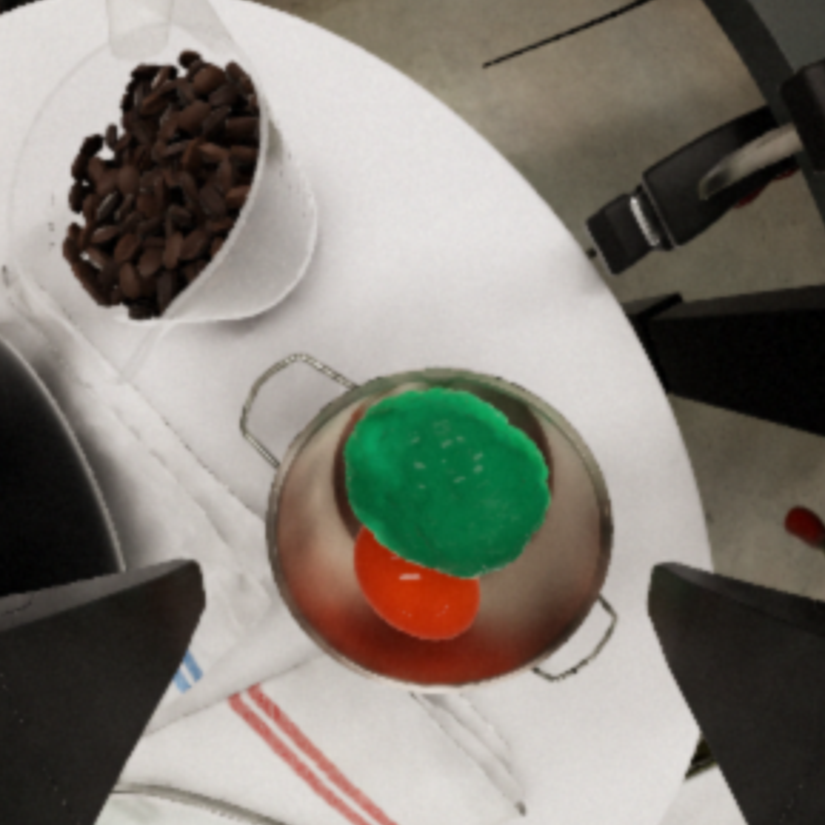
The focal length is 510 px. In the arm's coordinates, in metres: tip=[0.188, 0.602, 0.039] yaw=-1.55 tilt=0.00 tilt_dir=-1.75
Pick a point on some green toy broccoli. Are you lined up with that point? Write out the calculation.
Green toy broccoli: pixel (472, 463)
Spot straight below the gripper: (426, 537)
Error right in the picture ≈ 0.010 m
Error up in the picture ≈ 0.020 m
Picture right, in the arm's axes = (cos(yaw), sin(yaw)) = (cos(-1.55), sin(-1.55)) = (0.021, -1.000)
Picture up, in the arm's axes = (-sin(yaw), cos(yaw)) = (1.000, 0.021)
Move = error right × picture right + error up × picture up = 0.010 × (0.021, -1.000) + 0.020 × (1.000, 0.021) = (0.020, -0.010) m
Goal = tip + move = (0.188, 0.602) + (0.020, -0.010) = (0.208, 0.592) m
Length of the move = √(0.020² + (-0.010)²) = 0.022 m
Lined up (within 0.02 m)? 0.022 ≥ 0.02, so no
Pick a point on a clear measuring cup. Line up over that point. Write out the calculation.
Clear measuring cup: pixel (141, 27)
Spot straight below the gripper: (426, 537)
Error right in the picture ≈ -0.074 m
Error up in the picture ≈ 0.133 m
Picture right, in the arm's axes = (cos(yaw), sin(yaw)) = (cos(-1.55), sin(-1.55)) = (0.021, -1.000)
Picture up, in the arm's axes = (-sin(yaw), cos(yaw)) = (1.000, 0.021)
Move = error right × picture right + error up × picture up = -0.074 × (0.021, -1.000) + 0.133 × (1.000, 0.021) = (0.131, 0.077) m
Goal = tip + move = (0.188, 0.602) + (0.131, 0.077) = (0.319, 0.679) m
Length of the move = √(0.131² + 0.077²) = 0.152 m
Lined up before the move (within 0.02 m)? 0.152 ≥ 0.02, so no
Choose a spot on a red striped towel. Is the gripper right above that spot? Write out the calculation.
Red striped towel: pixel (401, 775)
Spot straight below the gripper: (426, 537)
Error right in the picture ≈ -0.016 m
Error up in the picture ≈ -0.163 m
Picture right, in the arm's axes = (cos(yaw), sin(yaw)) = (cos(-1.55), sin(-1.55)) = (0.021, -1.000)
Picture up, in the arm's axes = (-sin(yaw), cos(yaw)) = (1.000, 0.021)
Move = error right × picture right + error up × picture up = -0.016 × (0.021, -1.000) + (-0.163) × (1.000, 0.021) = (-0.163, 0.013) m
Goal = tip + move = (0.188, 0.602) + (-0.163, 0.013) = (0.025, 0.615) m
Length of the move = √((-0.163)² + 0.013²) = 0.164 m
Lined up (within 0.02 m)? 0.164 ≥ 0.02, so no
